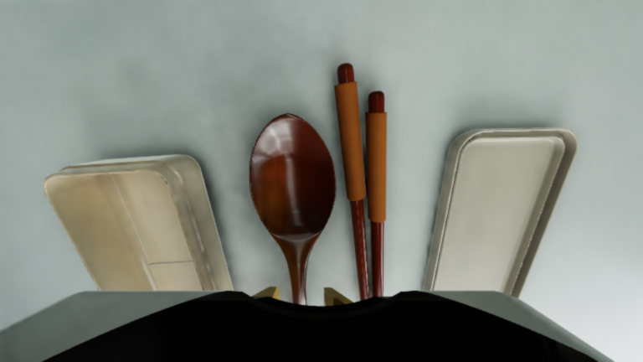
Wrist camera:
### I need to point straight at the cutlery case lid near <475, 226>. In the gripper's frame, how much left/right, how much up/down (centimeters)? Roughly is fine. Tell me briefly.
It's 10 cm right and 3 cm up.

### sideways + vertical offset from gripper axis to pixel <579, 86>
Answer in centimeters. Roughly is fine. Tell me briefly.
The gripper should go 13 cm right and 10 cm up.

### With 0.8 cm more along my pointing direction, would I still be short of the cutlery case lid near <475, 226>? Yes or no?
Yes

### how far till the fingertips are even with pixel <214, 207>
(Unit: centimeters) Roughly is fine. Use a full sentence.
The approach depth from the fingertips to pixel <214, 207> is about 2 cm.

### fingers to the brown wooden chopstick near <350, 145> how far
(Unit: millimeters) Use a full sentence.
The separation between the fingertips and the brown wooden chopstick near <350, 145> measures 82 mm.

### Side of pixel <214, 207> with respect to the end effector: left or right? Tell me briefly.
To grasp pixel <214, 207>, the jaws have to slide left.

